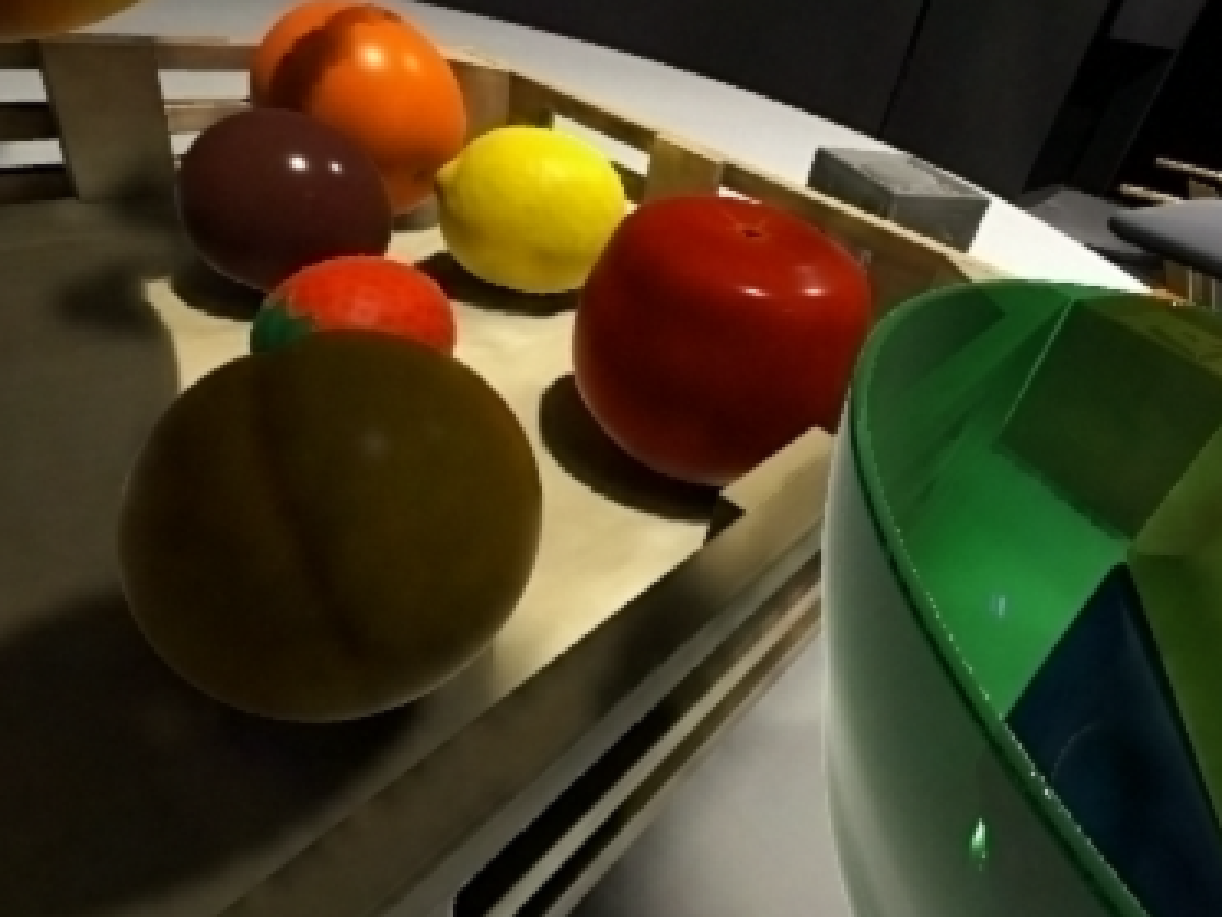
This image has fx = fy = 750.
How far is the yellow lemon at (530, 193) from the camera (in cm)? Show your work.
True size ≈ 5.0 cm
Edge pixels: (530, 129), (530, 292)
Size in the image = 292 - 129 = 163 px
Depth = focal length × true size / size in the image = 750 × 5.0 / 163 = 23.0 cm
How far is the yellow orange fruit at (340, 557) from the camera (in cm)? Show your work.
True size ≈ 5.2 cm
Edge pixels: (268, 352), (393, 706)
Size in the image = √((393 - 268)² + (706 - 352)²) = 375 px
Depth = focal length × true size / size in the image = 750 × 5.2 / 375 = 10.4 cm
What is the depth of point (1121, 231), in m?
1.318
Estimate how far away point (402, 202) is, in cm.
27.1
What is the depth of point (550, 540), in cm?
16.4
